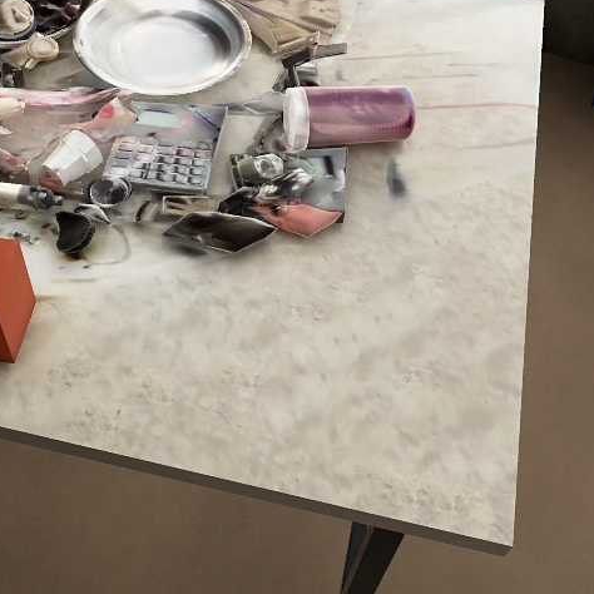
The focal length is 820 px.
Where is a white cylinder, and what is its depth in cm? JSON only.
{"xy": [21, 197], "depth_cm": 95.1}
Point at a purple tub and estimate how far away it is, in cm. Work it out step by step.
Location: (326, 104)
Edges: (283, 118), (415, 116)
Size in the image = √((415 − 283)² + (118 − 116)²) = 132 px
Actual size ≈ 17.5 cm
Distance = focal length × actual size ÷ size in the image = 820 × 17.5 ÷ 132 = 108.7 cm
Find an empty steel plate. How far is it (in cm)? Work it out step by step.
Location: (137, 20)
Edges: (72, 40), (251, 40)
Size in the image = 251 − 72 = 179 px
Actual size ≈ 24.6 cm
Distance = focal length × actual size ÷ size in the image = 820 × 24.6 ÷ 179 = 112.7 cm
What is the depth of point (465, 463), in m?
0.826
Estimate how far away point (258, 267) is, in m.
0.954
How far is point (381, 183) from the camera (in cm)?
105.6
